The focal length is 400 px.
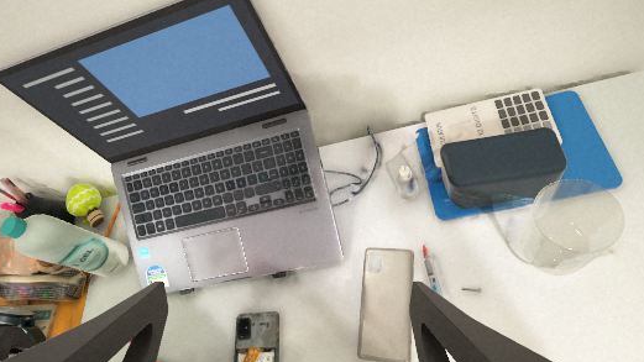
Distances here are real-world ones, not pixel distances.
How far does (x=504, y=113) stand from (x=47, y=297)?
0.86 meters

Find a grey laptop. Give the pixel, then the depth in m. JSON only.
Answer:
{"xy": [179, 119], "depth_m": 0.600}

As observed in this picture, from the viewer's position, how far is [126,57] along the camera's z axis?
49.6cm

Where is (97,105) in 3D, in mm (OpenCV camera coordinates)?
(-321, -108, 562)

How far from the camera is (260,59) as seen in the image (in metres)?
0.52

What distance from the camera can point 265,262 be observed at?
2.087 feet

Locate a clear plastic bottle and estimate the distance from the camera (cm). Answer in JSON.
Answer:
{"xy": [412, 187], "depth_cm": 59.2}

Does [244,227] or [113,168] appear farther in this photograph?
[113,168]

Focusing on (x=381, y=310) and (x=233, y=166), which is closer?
(x=381, y=310)

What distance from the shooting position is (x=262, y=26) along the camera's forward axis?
18.73 inches

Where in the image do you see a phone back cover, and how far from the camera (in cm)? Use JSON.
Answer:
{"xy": [377, 294], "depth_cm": 58.4}

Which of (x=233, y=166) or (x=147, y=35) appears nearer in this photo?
(x=147, y=35)

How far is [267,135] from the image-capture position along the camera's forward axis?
61.8 centimetres

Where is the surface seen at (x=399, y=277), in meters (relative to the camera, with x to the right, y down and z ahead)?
(0.111, 0.138, 0.584)

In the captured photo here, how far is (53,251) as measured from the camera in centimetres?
60.3

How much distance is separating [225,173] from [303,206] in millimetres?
137

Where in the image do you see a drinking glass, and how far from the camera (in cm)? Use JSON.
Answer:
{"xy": [566, 234], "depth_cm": 53.8}

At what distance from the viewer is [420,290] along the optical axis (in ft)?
0.45

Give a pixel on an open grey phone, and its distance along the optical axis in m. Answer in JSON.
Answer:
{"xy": [265, 346], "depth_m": 0.596}

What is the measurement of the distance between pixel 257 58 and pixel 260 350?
16.40 inches

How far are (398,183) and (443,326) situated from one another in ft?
1.55

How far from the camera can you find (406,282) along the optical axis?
0.58m
